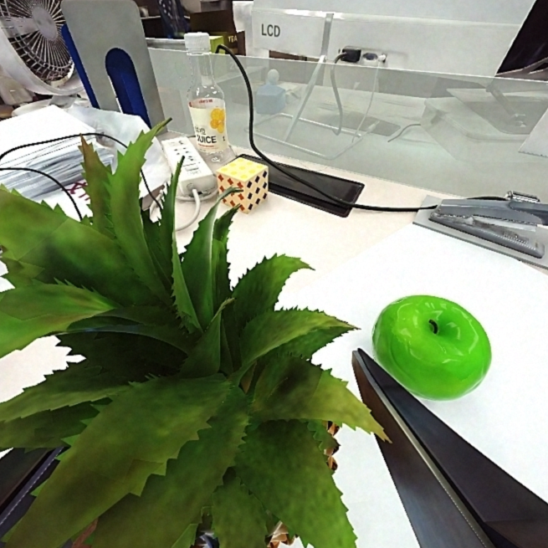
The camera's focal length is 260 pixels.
A string stretched from the pineapple at (237, 418) to the green apple at (448, 333) would measure 195 millimeters.
For the point at (332, 330) versus the pineapple at (237, 418), the deeper object is the point at (332, 330).
From the lens, the green apple at (448, 333) is about 198 millimeters away.
The estimated distance from the clear drink bottle at (206, 123) to the black cable at (274, 164) is 157 millimeters.
The straight-line distance between the point at (478, 211) and the point at (381, 547) is 367 millimeters.
Between the point at (335, 299) and the black cable at (274, 164), the greater distance from the camera belongs to the black cable at (274, 164).
The depth of the clear drink bottle at (206, 123) is 437 millimeters.
Checking the point at (120, 94) against the point at (85, 67), the farther from the camera turns out to be the point at (120, 94).
